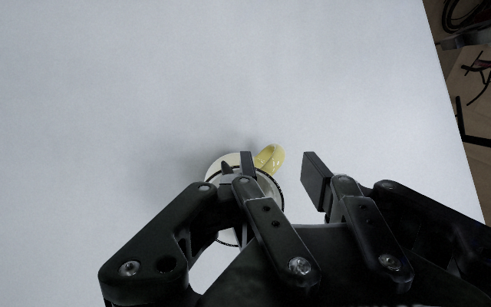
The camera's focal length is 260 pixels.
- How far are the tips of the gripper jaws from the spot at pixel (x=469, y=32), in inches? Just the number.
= 16.0
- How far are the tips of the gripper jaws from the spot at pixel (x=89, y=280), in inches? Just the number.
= 14.8
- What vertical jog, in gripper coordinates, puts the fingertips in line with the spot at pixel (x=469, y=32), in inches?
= up 3.4
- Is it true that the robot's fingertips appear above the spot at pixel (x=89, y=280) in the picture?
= yes
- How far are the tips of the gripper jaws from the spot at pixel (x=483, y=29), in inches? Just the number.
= 15.5
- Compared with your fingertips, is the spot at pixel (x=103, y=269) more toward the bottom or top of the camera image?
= bottom
